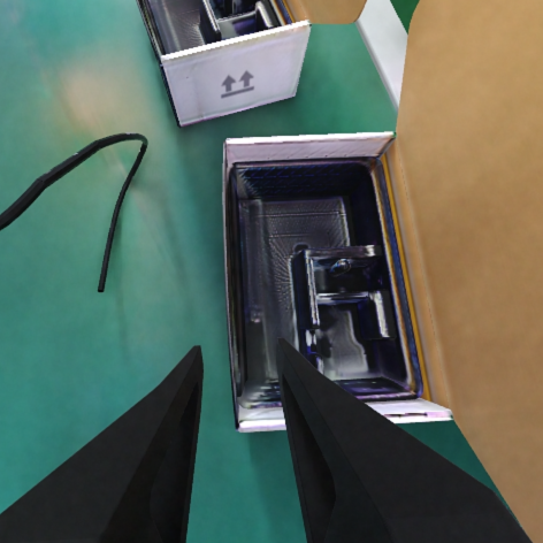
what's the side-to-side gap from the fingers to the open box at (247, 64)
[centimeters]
1.1 centimeters to the right.
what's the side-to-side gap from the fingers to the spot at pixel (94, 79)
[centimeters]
13.4 centimeters to the left.
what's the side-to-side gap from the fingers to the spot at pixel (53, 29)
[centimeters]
18.1 centimeters to the left.
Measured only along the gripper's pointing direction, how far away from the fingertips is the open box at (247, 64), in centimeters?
About 16.6 centimeters.
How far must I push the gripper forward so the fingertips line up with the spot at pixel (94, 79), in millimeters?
About 223 millimeters.
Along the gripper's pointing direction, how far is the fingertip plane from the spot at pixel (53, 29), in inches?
About 10.3 inches.
